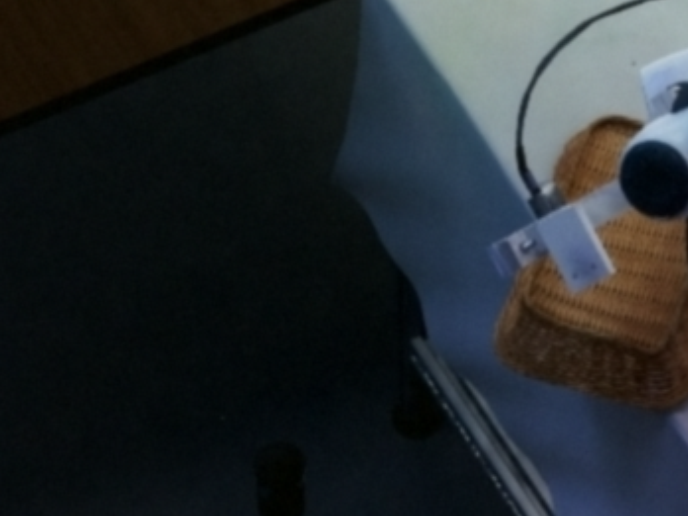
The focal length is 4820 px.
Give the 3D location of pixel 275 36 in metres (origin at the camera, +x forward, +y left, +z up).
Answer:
(5.647, 0.080, 0.259)

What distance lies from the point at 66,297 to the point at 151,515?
0.309m

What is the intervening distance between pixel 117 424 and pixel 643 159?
4.422 ft

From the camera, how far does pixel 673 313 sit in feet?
14.515

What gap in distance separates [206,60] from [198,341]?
0.398 metres

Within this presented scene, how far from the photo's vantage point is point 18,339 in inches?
212.66

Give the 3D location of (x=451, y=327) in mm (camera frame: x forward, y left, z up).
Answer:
(4850, -108, -70)

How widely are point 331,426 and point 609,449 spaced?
0.778m

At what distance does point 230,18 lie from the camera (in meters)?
4.741

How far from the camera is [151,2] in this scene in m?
4.754

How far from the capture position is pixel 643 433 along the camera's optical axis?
14.777 ft

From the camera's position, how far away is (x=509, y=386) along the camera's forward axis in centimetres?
476.8

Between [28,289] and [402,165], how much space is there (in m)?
0.746

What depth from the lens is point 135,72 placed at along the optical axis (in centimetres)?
471.6

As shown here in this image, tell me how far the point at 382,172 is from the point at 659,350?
573 mm

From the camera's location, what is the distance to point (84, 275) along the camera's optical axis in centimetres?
545.1

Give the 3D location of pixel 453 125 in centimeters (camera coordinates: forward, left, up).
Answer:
(468.0, -10.6, 12.9)

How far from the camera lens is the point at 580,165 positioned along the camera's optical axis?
14.836 feet
